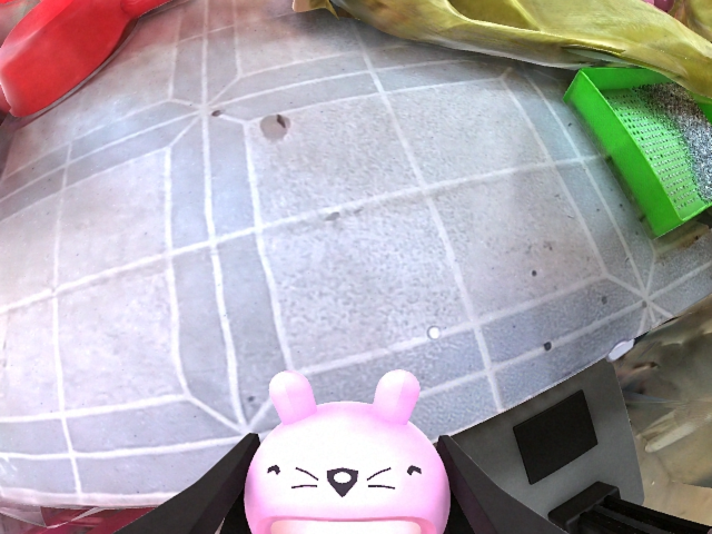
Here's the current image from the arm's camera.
Camera-to-point at column 365, row 9 range? Give it in m.
0.250
Give the 3D distance separating the point at column 464, row 326 and the point at column 660, row 162. Give it in m.
0.247
Could you work out the distance between the green tray seen at column 616, row 134 and the point at column 491, row 188? Give it in m.
0.121
How much extra distance from the camera does the point at column 660, row 162 have compared with the point at column 81, row 315? Give it in m.
0.034
What depth would a depth sensor at the camera report for the green tray seen at column 616, row 134? Give it in m.
0.210
From where this photo was taken, how far away is the point at column 491, row 188? Give it in m.
0.224
